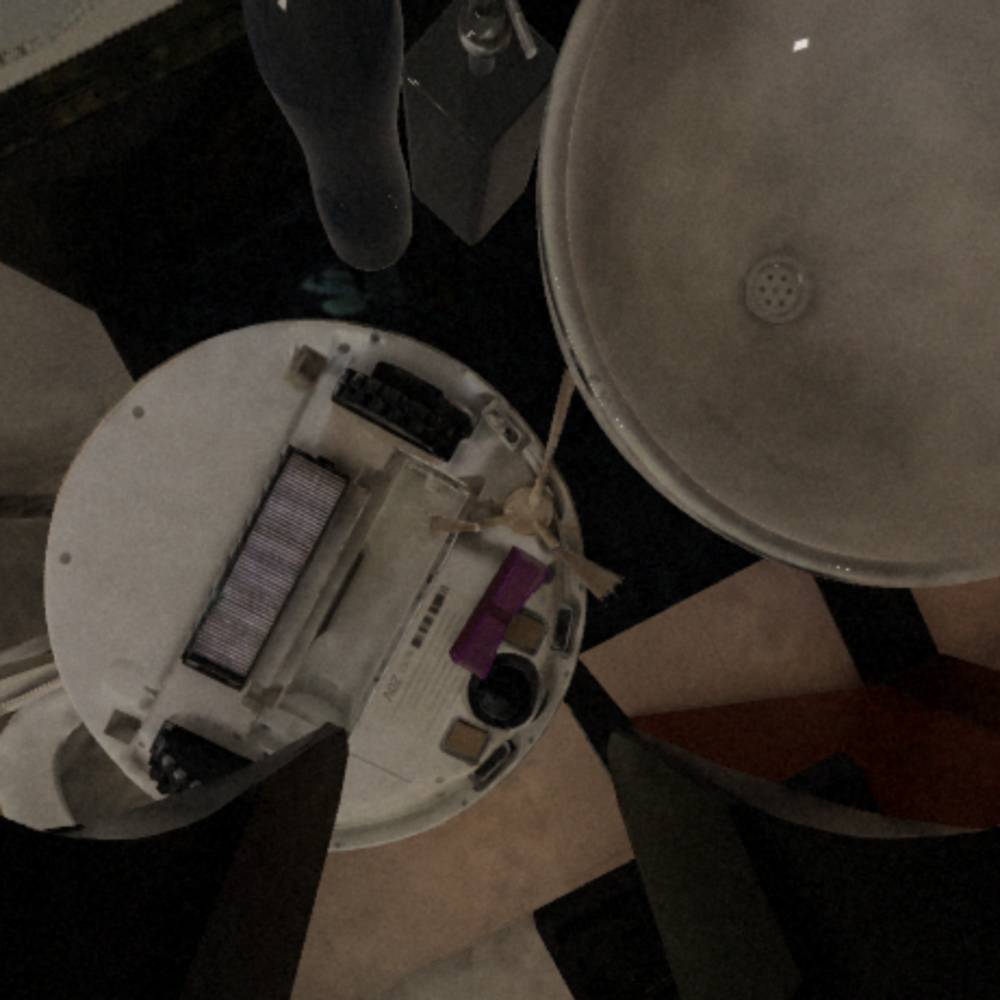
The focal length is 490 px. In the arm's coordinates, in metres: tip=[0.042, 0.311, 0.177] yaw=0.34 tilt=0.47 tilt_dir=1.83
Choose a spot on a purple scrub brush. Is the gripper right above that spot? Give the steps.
Purple scrub brush: at (467, 647)
Where the gripper would land: (454, 587)
Offset right in the picture ≈ 0.007 m
Offset up in the picture ≈ -0.029 m
Picture right, in the arm's axes = (cos(yaw), sin(yaw)) = (cos(0.34), sin(0.34)) = (0.943, 0.333)
Picture up, in the arm's axes = (-sin(yaw), cos(yaw)) = (-0.333, 0.943)
Move = offset right × picture right + offset up × picture up = 0.007 × (0.943, 0.333) + (-0.029) × (-0.333, 0.943) = (0.016, -0.025) m
Target = tip + move = (0.042, 0.311) + (0.016, -0.025) = (0.058, 0.286) m
Distance to move = √(0.016² + (-0.025)²) = 0.030 m
Lined up (within 0.02 m)? 0.030 ≥ 0.02, so no
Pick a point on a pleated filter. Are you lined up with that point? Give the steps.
Pleated filter: at (257, 588)
Where the gripper would land: (454, 587)
Offset right in the picture ≈ -0.120 m
Offset up in the picture ≈ 0.001 m
Picture right, in the arm's axes = (cos(yaw), sin(yaw)) = (cos(0.34), sin(0.34)) = (0.943, 0.333)
Picture up, in the arm's axes = (-sin(yaw), cos(yaw)) = (-0.333, 0.943)
Move = offset right × picture right + offset up × picture up = -0.120 × (0.943, 0.333) + 0.001 × (-0.333, 0.943) = (-0.113, -0.039) m
Target = tip + move = (0.042, 0.311) + (-0.113, -0.039) = (-0.071, 0.272) m
Distance to move = √((-0.113)² + (-0.039)²) = 0.120 m
Lined up (within 0.02 m)? 0.120 ≥ 0.02, so no
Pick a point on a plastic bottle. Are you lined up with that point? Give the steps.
Plastic bottle: at (309, 50)
Where the gripper would land: (454, 587)
Offset right in the picture ≈ -0.058 m
Offset up in the picture ≈ 0.228 m
Picture right, in the arm's axes = (cos(yaw), sin(yaw)) = (cos(0.34), sin(0.34)) = (0.943, 0.333)
Picture up, in the arm's axes = (-sin(yaw), cos(yaw)) = (-0.333, 0.943)
Move = offset right × picture right + offset up × picture up = -0.058 × (0.943, 0.333) + 0.228 × (-0.333, 0.943) = (-0.131, 0.196) m
Target = tip + move = (0.042, 0.311) + (-0.131, 0.196) = (-0.089, 0.507) m
Distance to move = √((-0.131)² + 0.196²) = 0.236 m
Lined up (within 0.02 m)? 0.236 ≥ 0.02, so no
